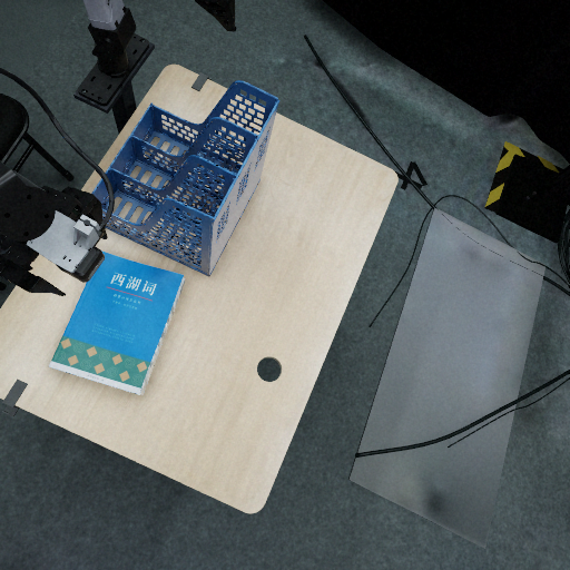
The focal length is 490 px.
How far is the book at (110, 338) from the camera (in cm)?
89.9
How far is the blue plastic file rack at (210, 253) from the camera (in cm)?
92.4
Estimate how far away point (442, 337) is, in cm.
166.0
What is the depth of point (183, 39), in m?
1.851
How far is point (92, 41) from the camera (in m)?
1.783
